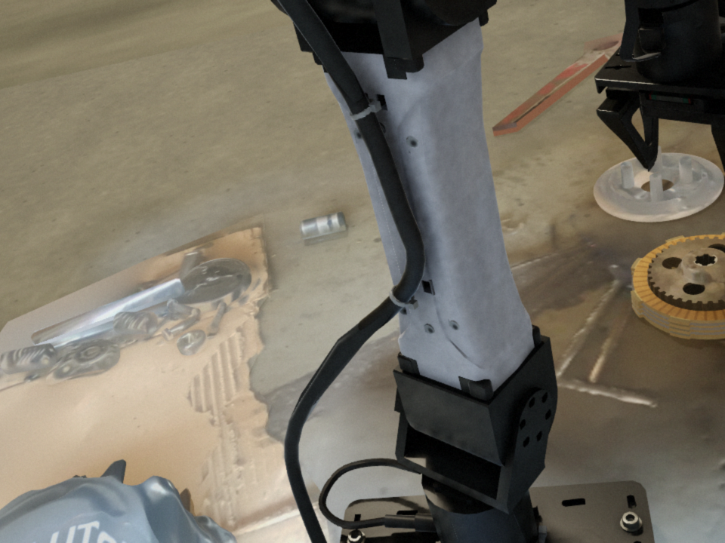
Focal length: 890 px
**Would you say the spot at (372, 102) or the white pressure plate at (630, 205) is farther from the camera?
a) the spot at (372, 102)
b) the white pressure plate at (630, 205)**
b)

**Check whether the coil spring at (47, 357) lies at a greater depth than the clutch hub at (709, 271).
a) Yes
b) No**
a)

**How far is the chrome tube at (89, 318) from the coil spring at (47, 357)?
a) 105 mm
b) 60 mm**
b)

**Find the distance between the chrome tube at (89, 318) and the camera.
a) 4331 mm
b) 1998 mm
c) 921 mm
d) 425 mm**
c)

